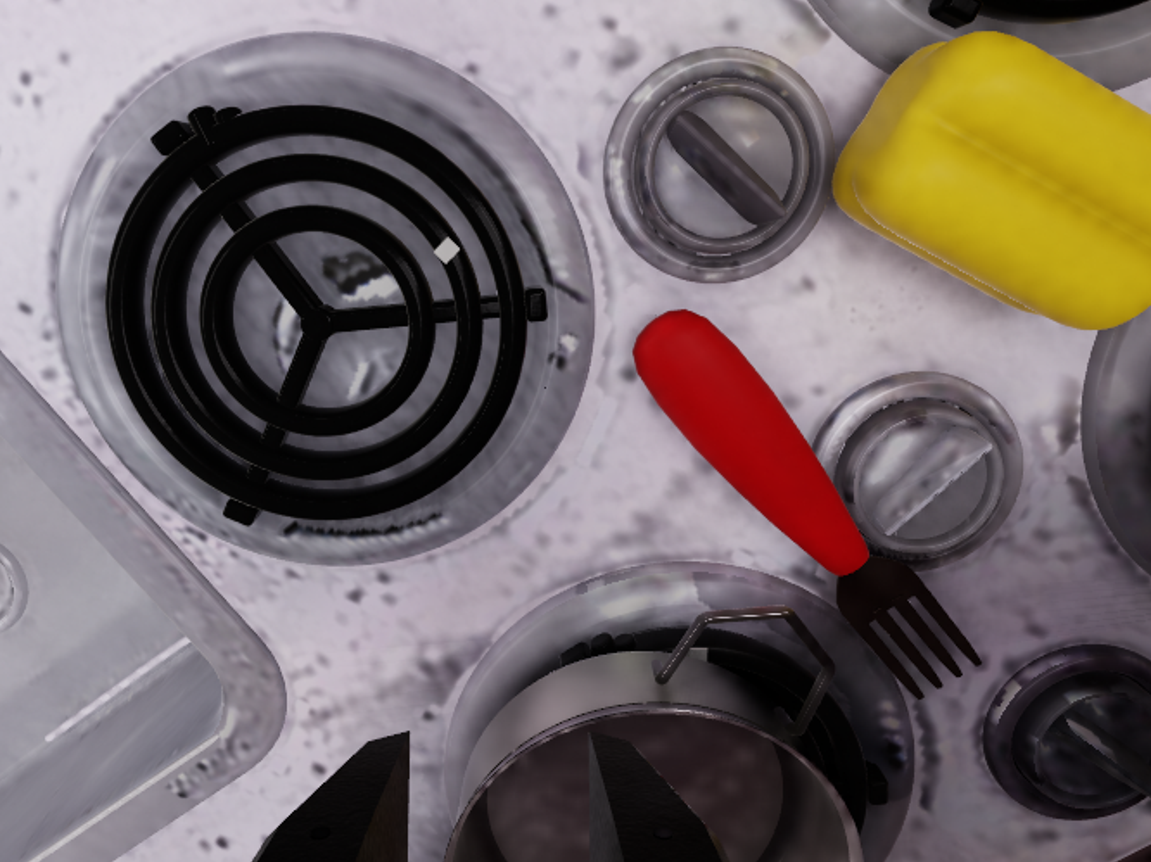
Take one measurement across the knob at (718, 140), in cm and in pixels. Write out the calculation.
Actual span: about 5.4 cm
Opposite edges: (718, 47), (718, 282)
Span in the image = 282 - 47 = 235 px
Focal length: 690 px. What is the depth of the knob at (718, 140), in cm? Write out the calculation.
Depth = focal length * actual span / span in the image = 690 * 5.4 / 235 = 15.9 cm
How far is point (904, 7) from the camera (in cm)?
15.4
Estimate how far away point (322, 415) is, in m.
0.172
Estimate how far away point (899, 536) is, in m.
0.181
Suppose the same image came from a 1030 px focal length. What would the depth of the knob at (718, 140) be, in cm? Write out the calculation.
Depth = focal length * actual span / span in the image = 1030 * 5.4 / 235 = 23.7 cm
